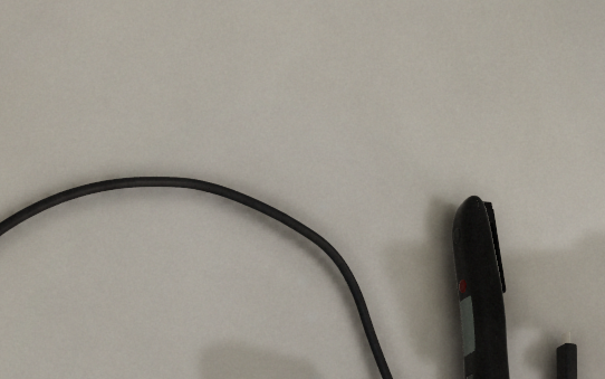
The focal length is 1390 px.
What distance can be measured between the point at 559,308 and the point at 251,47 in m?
0.211

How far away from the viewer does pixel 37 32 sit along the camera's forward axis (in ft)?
1.968

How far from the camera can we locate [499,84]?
0.752 meters

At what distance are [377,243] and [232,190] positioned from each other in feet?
0.279

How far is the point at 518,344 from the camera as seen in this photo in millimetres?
696

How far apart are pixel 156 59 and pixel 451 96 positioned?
0.174 meters

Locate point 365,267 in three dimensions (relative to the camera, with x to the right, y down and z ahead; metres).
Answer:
(0.030, 0.037, 0.658)

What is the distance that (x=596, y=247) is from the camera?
2.466 ft

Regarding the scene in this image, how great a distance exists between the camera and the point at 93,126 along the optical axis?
23.63 inches

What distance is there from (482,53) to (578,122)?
7.2cm

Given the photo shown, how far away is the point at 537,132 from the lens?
0.756 meters

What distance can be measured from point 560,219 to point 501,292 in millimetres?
93

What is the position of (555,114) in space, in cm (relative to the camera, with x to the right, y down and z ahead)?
(14.0, -4.1, 76.9)

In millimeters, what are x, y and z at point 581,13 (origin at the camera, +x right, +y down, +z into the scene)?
(163, -103, 811)

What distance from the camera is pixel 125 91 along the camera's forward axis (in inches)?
24.23

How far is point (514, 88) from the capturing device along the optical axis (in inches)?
29.80

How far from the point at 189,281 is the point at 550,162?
0.801 ft

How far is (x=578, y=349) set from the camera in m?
0.719
